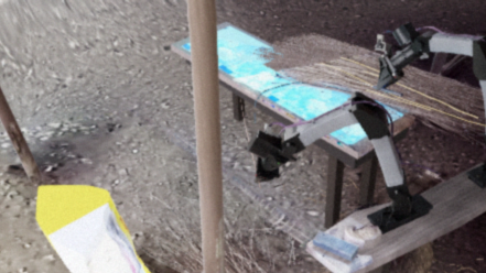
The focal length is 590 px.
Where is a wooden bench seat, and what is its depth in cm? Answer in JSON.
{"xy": [454, 198], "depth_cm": 199.1}
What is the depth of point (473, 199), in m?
1.98
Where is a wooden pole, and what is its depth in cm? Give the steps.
Position in the image: (208, 113)
Opposite edges: (198, 176), (222, 175)
Size in the image = sqrt((222 - 198)^2 + (176 - 175)^2) = 24 px
Real size ≈ 6.7 cm
Distance from the camera = focal length * real size / size in the image = 590 * 6.7 / 24 = 164.7 cm
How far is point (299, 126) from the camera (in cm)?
176.3
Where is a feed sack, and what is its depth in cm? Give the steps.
Position in the image: (67, 225)
Opposite edges: (70, 271), (133, 243)
Size in the image = sqrt((133 - 70)^2 + (271 - 243)^2) = 69 px
Real size ≈ 22.6 cm
Distance from the camera = focal length * real size / size in the image = 590 * 22.6 / 69 = 193.2 cm
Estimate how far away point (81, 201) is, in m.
1.92
